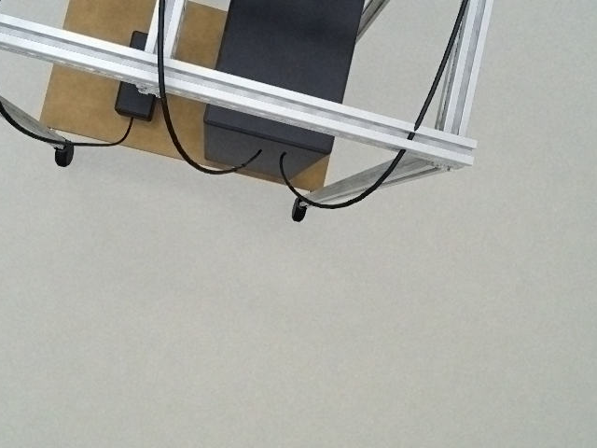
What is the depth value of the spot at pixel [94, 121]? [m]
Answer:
0.854 metres
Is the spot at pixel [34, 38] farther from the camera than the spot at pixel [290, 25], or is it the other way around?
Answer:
the spot at pixel [290, 25]
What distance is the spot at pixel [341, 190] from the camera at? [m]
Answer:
0.697 metres
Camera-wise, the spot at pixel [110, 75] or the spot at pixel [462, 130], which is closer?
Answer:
the spot at pixel [110, 75]
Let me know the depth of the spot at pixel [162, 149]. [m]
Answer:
0.874 metres
